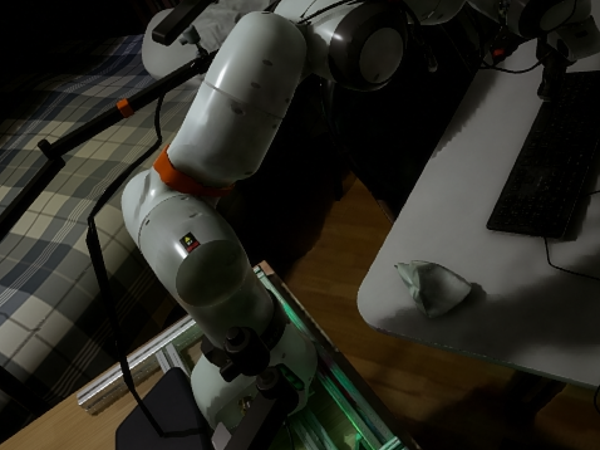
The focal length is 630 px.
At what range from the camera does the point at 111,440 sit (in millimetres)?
1144

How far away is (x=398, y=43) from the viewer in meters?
0.749

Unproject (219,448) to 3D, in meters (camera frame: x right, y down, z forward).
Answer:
(-0.115, 0.317, 0.915)

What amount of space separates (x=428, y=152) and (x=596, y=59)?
1.366 feet

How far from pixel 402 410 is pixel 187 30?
115.6 centimetres

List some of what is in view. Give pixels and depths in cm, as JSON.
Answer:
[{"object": "tissue", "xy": [431, 298], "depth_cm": 105.6}, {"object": "black keyboard", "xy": [527, 210], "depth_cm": 112.0}]

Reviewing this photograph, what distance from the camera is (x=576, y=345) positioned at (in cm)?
94.0

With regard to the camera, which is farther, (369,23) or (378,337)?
(378,337)

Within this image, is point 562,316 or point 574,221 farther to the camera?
point 574,221

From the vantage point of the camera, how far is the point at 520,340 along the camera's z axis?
0.979 metres

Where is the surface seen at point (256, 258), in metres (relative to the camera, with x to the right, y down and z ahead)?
(-0.165, 0.126, 2.414)

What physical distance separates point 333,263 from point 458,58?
962 millimetres

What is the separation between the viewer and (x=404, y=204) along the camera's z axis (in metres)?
1.323

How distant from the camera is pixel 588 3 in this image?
1.028m

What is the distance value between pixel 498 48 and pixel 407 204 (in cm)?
34.5

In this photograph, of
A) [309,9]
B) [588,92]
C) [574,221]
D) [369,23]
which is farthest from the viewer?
[588,92]

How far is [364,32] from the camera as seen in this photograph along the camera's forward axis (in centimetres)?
72.3

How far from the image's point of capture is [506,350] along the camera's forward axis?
3.205 feet
